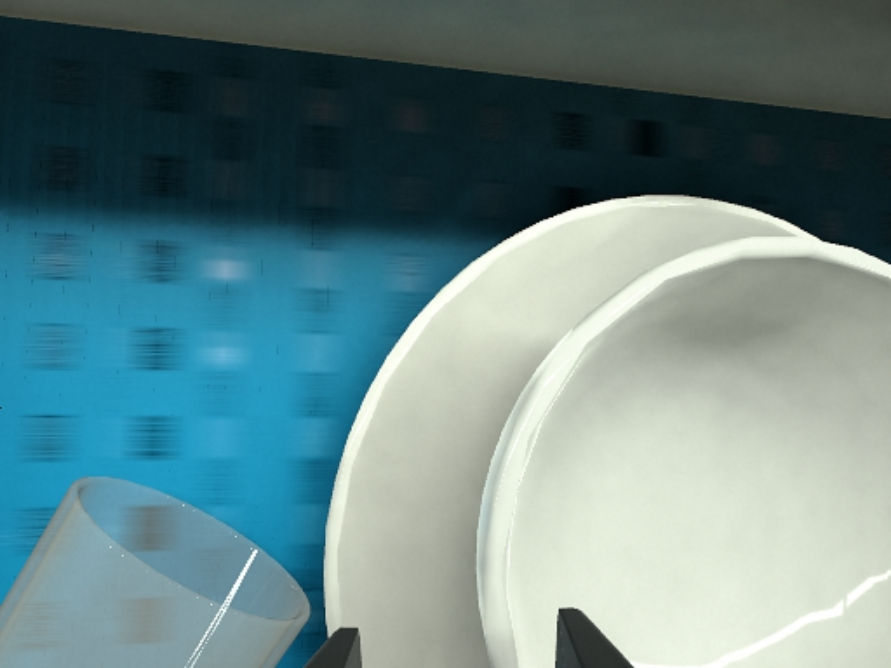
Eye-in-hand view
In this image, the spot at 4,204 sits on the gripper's left.
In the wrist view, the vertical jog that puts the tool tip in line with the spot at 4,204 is 0.051 m up.
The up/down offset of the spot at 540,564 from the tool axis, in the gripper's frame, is 0.018 m down.
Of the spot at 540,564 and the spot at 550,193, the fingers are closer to the spot at 540,564.
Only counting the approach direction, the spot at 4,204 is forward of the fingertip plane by 0.069 m.
